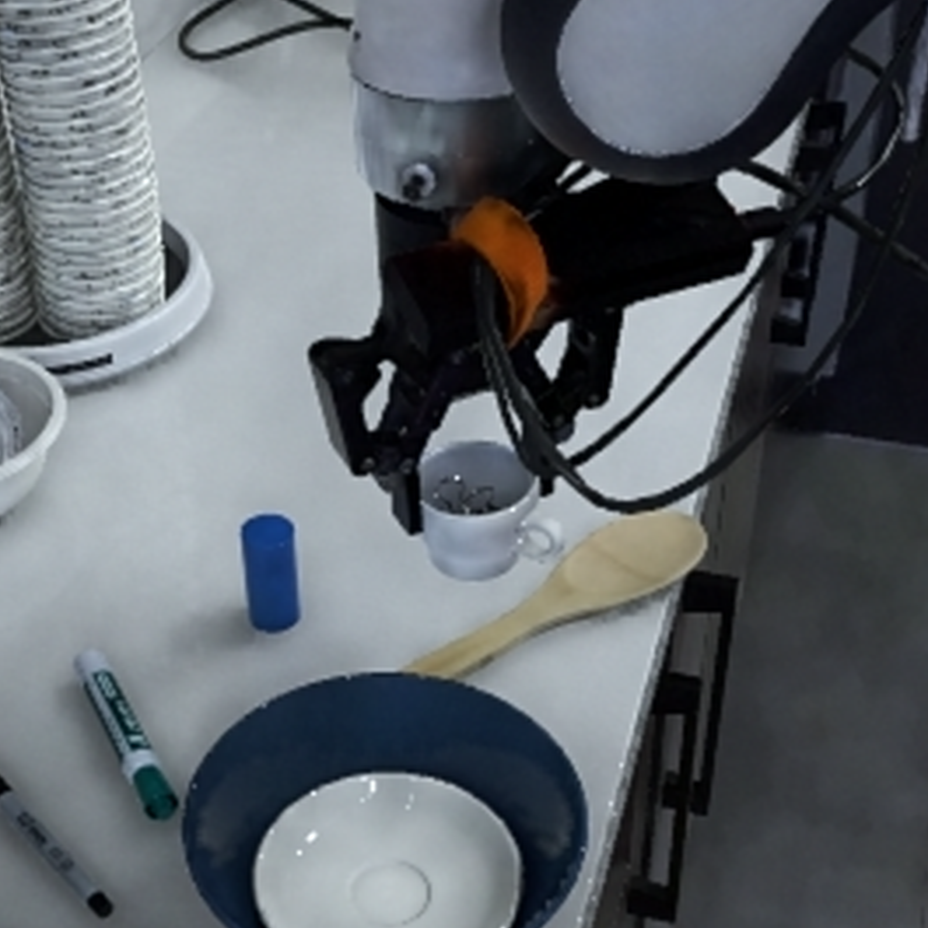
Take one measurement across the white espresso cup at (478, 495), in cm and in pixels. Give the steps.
Real size ≈ 6.8 cm
Opposite edges: (461, 441), (505, 574)
Size in pixels = √((505 - 461)² + (574 - 441)²) = 140 px
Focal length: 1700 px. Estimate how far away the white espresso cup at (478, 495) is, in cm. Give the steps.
Distance = focal length × real size / size in pixels = 1700 × 6.8 / 140 = 82.6 cm
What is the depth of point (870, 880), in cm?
183.5
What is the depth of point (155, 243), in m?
1.143
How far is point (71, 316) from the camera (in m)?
1.143
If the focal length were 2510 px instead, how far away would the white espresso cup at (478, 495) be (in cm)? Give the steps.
Distance = focal length × real size / size in pixels = 2510 × 6.8 / 140 = 121.9 cm
